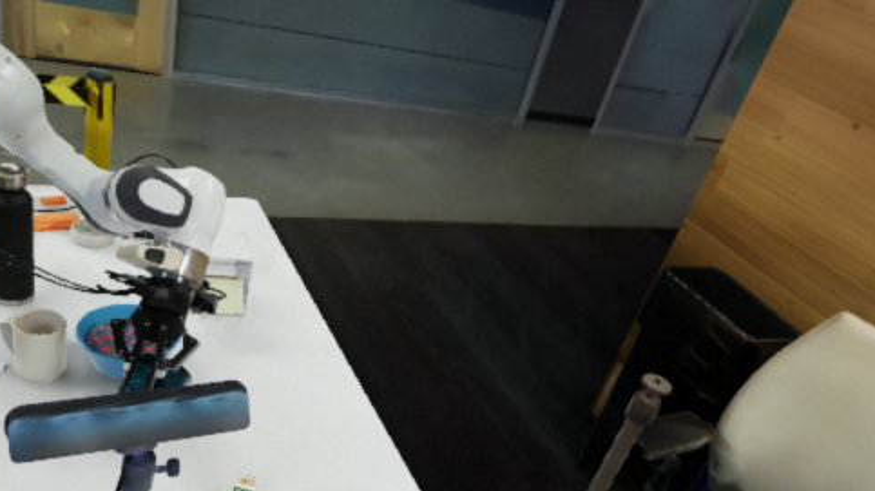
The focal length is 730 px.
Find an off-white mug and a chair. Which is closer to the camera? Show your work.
Off-white mug: pixel (28, 336), depth ≈ 118.8 cm
Chair: pixel (834, 415), depth ≈ 165.8 cm
Compare the depths: 118.8 < 165.8
Answer: off-white mug
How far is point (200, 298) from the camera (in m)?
1.21
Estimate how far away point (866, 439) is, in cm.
161.7
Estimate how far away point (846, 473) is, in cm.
162.3
